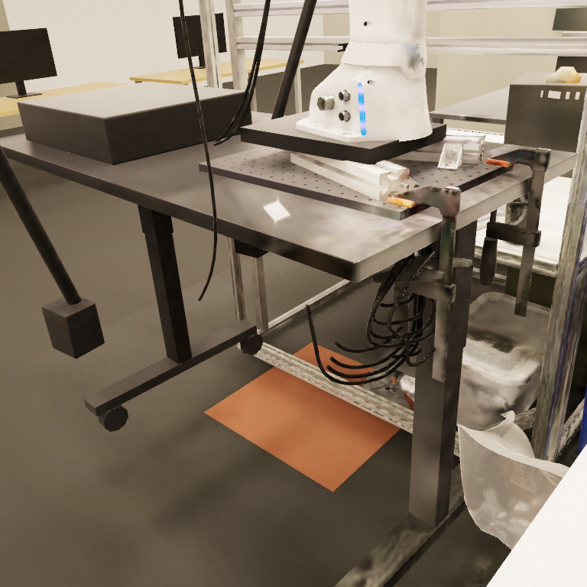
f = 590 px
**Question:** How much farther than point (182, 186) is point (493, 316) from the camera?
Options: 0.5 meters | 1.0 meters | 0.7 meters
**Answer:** 1.0 meters

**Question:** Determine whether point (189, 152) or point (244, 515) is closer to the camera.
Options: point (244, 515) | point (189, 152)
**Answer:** point (189, 152)

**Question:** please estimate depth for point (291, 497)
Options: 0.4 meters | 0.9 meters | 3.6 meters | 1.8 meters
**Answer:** 1.8 meters

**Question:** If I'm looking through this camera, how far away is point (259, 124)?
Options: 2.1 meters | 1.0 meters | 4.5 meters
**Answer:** 1.0 meters

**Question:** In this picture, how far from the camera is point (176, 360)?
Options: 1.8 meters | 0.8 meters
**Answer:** 1.8 meters

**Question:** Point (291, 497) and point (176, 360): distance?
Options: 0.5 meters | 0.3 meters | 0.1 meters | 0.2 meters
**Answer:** 0.5 meters

